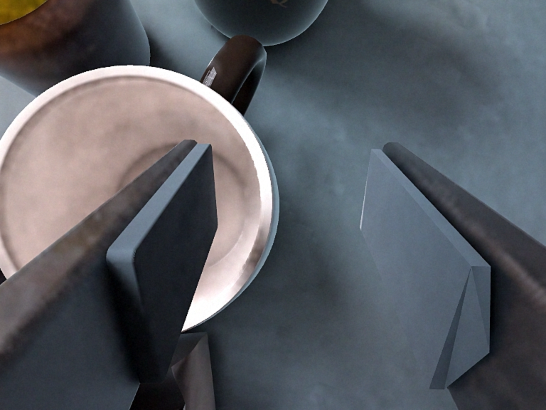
What's the z-distance of the spot at (137, 168) from the camera, in metres? No need to be exact. Number only.
0.15
From where this photo was taken, how far away is the spot at (249, 331), in metres? No need to be exact. Number only.
0.16
From this vantage point, how far off is the spot at (304, 400), in metres? No need to be exact. Number only.
0.16
Which is more close to camera, the spot at (175, 15) or the spot at (40, 243)?
spot at (40, 243)
The spot at (534, 195) is how far from the camera, in metres? No need to be exact. Number only.
0.18
